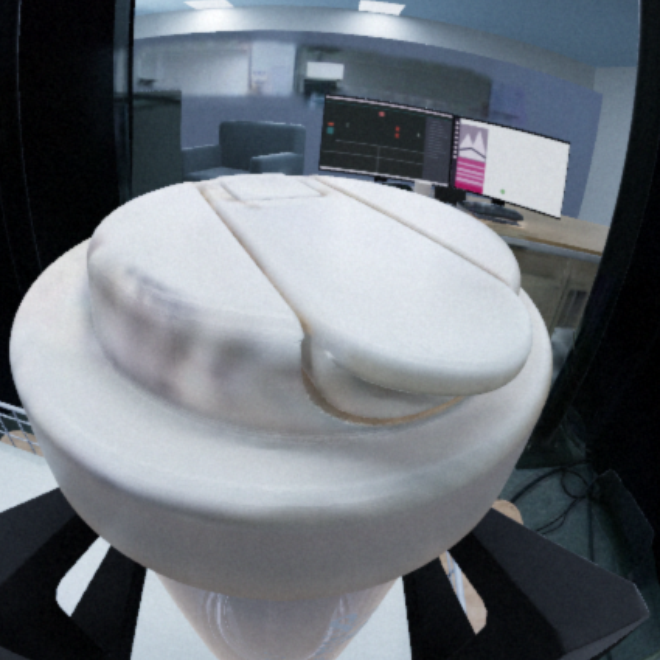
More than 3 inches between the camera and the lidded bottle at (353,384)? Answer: No
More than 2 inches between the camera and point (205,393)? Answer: No
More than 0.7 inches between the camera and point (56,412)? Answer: Yes
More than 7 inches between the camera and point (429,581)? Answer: No
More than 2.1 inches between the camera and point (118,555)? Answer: Yes
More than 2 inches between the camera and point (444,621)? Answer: Yes
